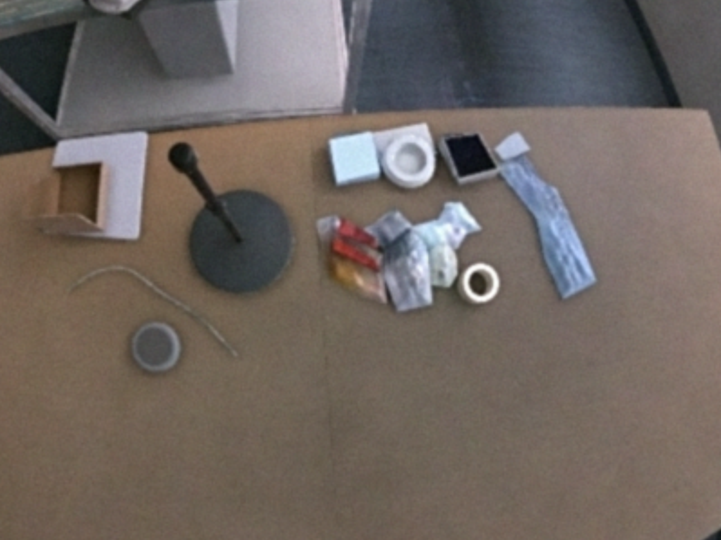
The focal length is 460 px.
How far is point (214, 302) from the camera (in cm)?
84.7
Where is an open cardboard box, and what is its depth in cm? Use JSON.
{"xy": [85, 192], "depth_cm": 89.7}
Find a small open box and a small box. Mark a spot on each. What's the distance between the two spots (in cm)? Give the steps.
Small open box: at (470, 163), depth ≈ 89.5 cm
Small box: at (358, 154), depth ≈ 90.0 cm
Gap in the image plane ≈ 23.2 cm
Depth gap = 90.0 - 89.5 = 0.5 cm
Distance = √(gap in the image plane² + depth gap²) = √(23.2² + 0.5²) = 23.2 cm
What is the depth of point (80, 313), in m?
0.83
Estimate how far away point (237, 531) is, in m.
0.71
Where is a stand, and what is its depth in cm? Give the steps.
Position in the image: (226, 239)
Edges: (193, 222), (276, 203)
Size in the image = √((276 - 193)² + (222 - 203)²) = 85 px
Actual size ≈ 16.9 cm
Depth = focal length × actual size / size in the image = 460 × 16.9 / 85 = 91.5 cm
